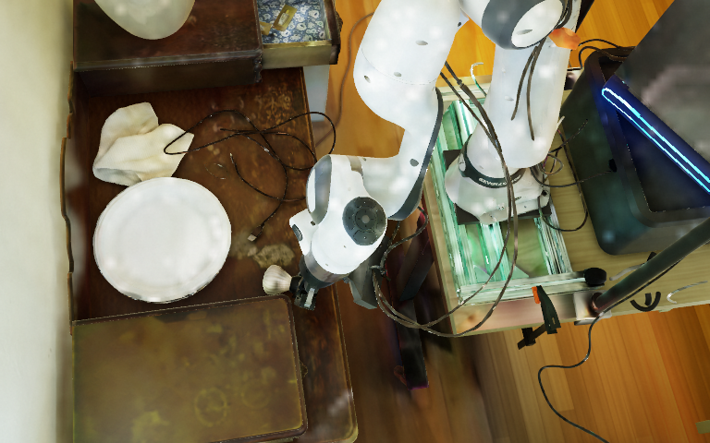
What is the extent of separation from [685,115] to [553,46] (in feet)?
1.544

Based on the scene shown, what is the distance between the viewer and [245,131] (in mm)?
1428

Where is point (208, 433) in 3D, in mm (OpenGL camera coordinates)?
(-237, -344, -1084)

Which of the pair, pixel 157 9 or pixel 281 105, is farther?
pixel 281 105

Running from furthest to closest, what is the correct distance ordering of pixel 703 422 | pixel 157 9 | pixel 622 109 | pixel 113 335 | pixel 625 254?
pixel 703 422 > pixel 625 254 > pixel 622 109 > pixel 157 9 > pixel 113 335

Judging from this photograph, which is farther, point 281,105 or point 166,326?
point 281,105

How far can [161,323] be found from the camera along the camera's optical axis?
114.7cm

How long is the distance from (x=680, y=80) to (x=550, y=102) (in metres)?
0.373

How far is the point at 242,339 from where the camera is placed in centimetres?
114.8

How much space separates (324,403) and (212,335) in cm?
25.1

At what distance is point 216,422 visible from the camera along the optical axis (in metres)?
1.091

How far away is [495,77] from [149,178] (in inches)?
28.65

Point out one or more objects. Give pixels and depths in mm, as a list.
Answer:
- shaving brush [271,281]: 1235 mm
- yellow packet [284,23]: 1520 mm
- black cable [255,233]: 1342 mm
- plate [183,229]: 1319 mm
- cream cloth [132,138]: 1360 mm

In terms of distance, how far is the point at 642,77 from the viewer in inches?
50.07

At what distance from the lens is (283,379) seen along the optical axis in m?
1.127

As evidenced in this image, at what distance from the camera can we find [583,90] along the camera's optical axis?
1414 mm

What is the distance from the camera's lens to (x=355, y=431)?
1.222 metres

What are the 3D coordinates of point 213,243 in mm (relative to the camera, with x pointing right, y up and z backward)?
(-278, -43, -1311)
